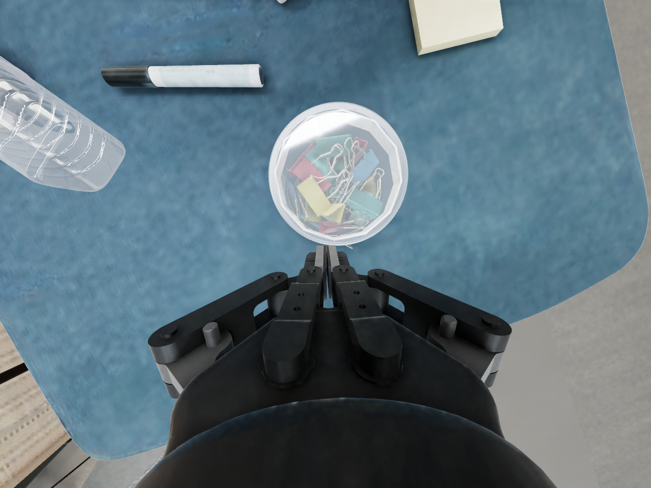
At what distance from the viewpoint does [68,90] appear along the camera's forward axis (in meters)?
0.21

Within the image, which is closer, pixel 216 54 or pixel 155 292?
pixel 216 54

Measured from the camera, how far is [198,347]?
0.08m

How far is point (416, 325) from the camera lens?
9.2 cm

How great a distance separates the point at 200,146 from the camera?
21.7 cm

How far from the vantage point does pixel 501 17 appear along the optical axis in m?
0.20

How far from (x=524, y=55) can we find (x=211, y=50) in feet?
1.00

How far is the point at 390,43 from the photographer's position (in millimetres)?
208

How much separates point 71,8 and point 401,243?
39.3 cm

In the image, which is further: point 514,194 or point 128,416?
point 128,416

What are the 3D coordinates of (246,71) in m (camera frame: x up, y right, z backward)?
(0.155, -0.071, -0.193)

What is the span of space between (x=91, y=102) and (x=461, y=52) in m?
0.37

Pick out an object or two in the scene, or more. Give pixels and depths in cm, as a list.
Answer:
- clear plastic bottle (35, 123): 15.9 cm
- white marker (243, 75): 19.4 cm

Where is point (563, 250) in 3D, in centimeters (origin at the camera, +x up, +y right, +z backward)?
(-0.7, 25.4, -22.9)

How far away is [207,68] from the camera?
19.3 centimetres

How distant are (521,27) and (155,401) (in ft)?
1.79

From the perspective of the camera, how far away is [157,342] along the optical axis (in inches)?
2.76
